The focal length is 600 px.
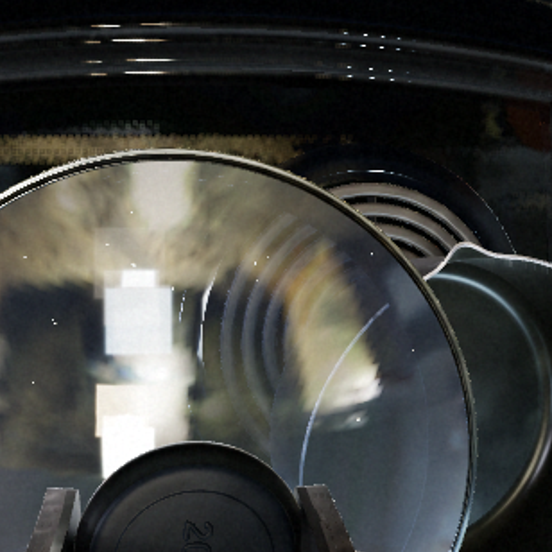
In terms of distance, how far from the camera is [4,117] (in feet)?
1.085

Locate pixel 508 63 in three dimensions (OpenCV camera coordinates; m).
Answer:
(0.167, -0.150, 0.386)

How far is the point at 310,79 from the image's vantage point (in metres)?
0.368

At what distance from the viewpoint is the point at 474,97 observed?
39.0cm

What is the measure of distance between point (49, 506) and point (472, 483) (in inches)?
5.53

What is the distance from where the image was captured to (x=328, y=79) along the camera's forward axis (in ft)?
1.214

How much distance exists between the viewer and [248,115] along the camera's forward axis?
0.359m

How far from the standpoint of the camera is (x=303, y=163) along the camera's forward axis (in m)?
0.361

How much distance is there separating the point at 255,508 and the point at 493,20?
1.131 feet

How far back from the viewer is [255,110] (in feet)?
1.182

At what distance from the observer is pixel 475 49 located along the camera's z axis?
375 mm

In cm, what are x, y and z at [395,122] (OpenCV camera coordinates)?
(7.9, -10.0, 37.8)

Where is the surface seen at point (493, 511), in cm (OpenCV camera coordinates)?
(15.4, 15.6, 37.1)

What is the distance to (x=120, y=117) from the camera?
0.345 m
